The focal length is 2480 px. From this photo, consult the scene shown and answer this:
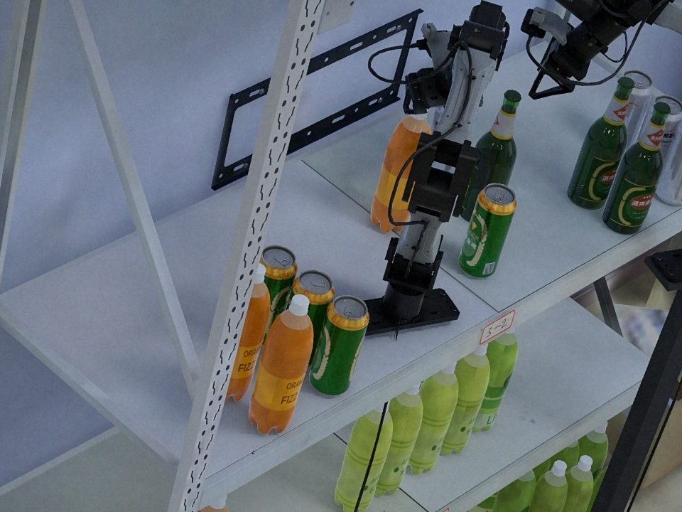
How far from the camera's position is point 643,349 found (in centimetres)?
548.1

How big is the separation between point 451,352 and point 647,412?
2.044 ft

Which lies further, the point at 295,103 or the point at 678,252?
the point at 678,252

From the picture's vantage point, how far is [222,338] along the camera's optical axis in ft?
11.299

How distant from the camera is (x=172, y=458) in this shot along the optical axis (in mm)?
3664

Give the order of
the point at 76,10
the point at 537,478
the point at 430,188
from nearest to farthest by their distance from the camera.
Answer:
the point at 76,10 → the point at 430,188 → the point at 537,478

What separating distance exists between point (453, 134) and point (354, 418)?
51.1 centimetres

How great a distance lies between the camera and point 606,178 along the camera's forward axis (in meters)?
4.360

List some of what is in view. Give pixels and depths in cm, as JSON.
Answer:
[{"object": "green beer bottle", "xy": [585, 173], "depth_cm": 436.2}, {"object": "black wall bracket", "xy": [315, 133], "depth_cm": 441.0}, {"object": "rack", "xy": [22, 31], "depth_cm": 351.1}]

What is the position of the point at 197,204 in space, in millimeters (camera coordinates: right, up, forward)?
(-243, 87, 4186)

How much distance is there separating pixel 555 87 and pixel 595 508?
0.992 meters

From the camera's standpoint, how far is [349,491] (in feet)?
14.262

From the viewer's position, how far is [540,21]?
4048mm

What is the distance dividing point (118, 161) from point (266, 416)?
0.508 metres

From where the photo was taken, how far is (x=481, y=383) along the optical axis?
4441mm

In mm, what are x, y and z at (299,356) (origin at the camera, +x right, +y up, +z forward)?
(-62, -149, 3680)

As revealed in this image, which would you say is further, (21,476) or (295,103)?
(21,476)

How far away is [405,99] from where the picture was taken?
4029 millimetres
